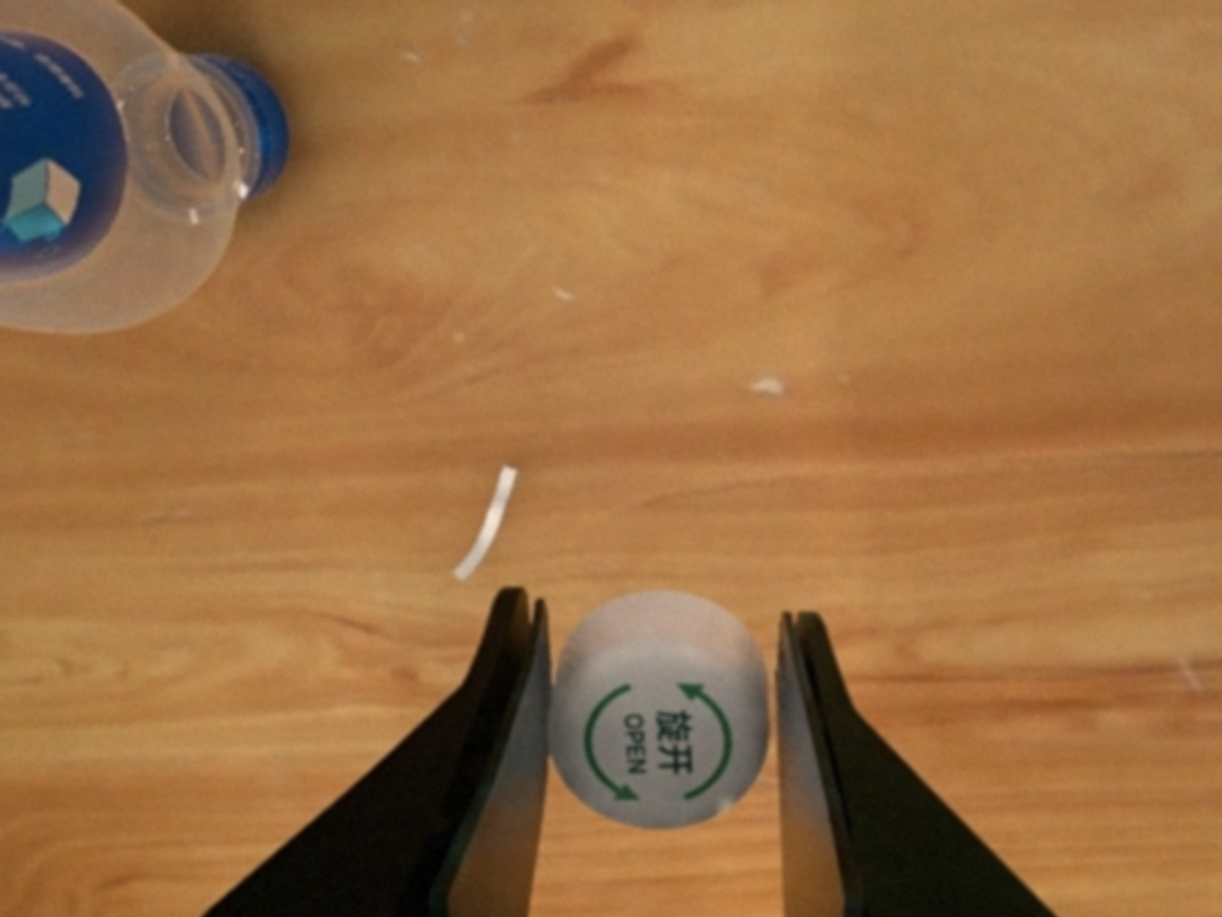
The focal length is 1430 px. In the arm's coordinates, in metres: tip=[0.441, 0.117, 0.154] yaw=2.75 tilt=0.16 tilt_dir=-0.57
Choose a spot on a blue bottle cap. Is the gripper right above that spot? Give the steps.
Blue bottle cap: at (266, 100)
Where the gripper would land: (760, 455)
Gap right in the image ≈ -0.100 m
Gap up in the image ≈ 0.071 m
Image right, in the arm's axes = (cos(yaw), sin(yaw)) = (cos(2.75), sin(2.75)) = (-0.924, 0.382)
Image up, in the arm's axes = (-sin(yaw), cos(yaw)) = (-0.382, -0.924)
Move = gap right * image right + gap up * image up = -0.100 * (-0.924, 0.382) + 0.071 * (-0.382, -0.924) = (0.065, -0.104) m
Goal = tip + move = (0.441, 0.117) + (0.065, -0.104) = (0.506, 0.013) m
Length of the move = sqrt(0.065^2 + (-0.104)^2) = 0.123 m
Lined up (within 0.02 m)? 0.123 >= 0.02, so no
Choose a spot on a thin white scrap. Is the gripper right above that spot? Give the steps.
Thin white scrap: at (488, 529)
Where the gripper would land: (760, 455)
Gap right in the image ≈ -0.061 m
Gap up in the image ≈ -0.020 m
Image right, in the arm's axes = (cos(yaw), sin(yaw)) = (cos(2.75), sin(2.75)) = (-0.924, 0.382)
Image up, in the arm's axes = (-sin(yaw), cos(yaw)) = (-0.382, -0.924)
Move = gap right * image right + gap up * image up = -0.061 * (-0.924, 0.382) + (-0.020) * (-0.382, -0.924) = (0.064, -0.005) m
Goal = tip + move = (0.441, 0.117) + (0.064, -0.005) = (0.505, 0.112) m
Length of the move = sqrt(0.064^2 + (-0.005)^2) = 0.064 m
Lined up (within 0.02 m)? 0.064 >= 0.02, so no
